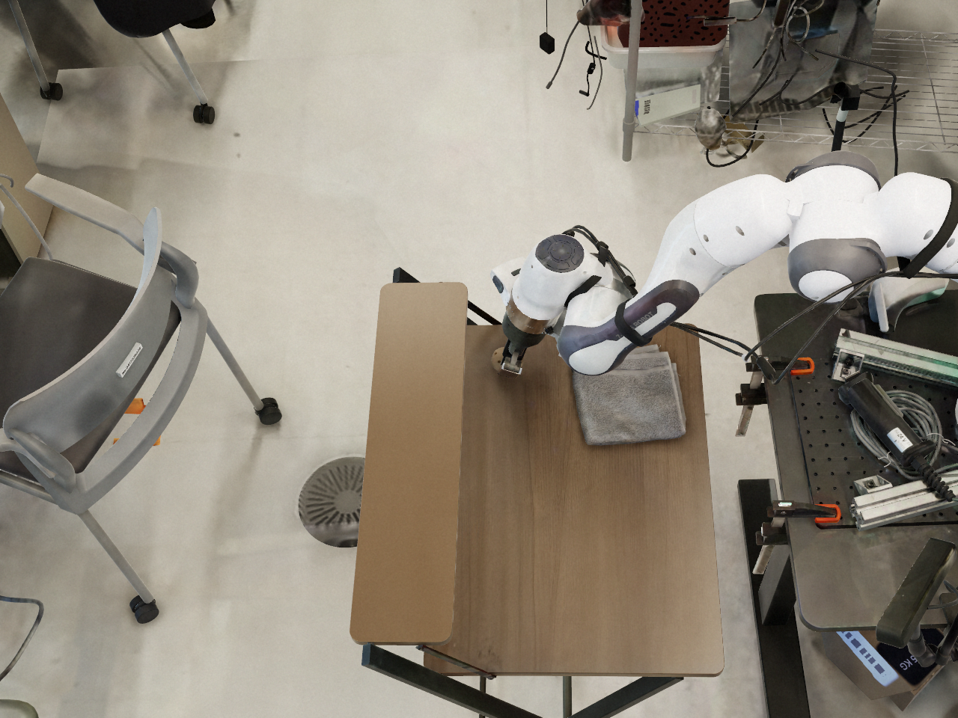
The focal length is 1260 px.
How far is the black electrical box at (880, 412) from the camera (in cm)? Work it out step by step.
Real size ≈ 17.0 cm
Edge pixels: (846, 376), (917, 452)
Apparent size = √((917 − 846)² + (452 − 376)²) = 104 px
Distance = focal length × real size ÷ apparent size = 1260 × 17.0 ÷ 104 = 206.0 cm
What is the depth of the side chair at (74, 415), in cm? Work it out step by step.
Real size ≈ 51.2 cm
Edge pixels: (5, 484), (195, 297)
Apparent size = √((195 − 5)² + (484 − 297)²) = 267 px
Distance = focal length × real size ÷ apparent size = 1260 × 51.2 ÷ 267 = 241.6 cm
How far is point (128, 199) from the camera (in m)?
3.376
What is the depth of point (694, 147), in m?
3.365
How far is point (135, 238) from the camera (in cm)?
245.6
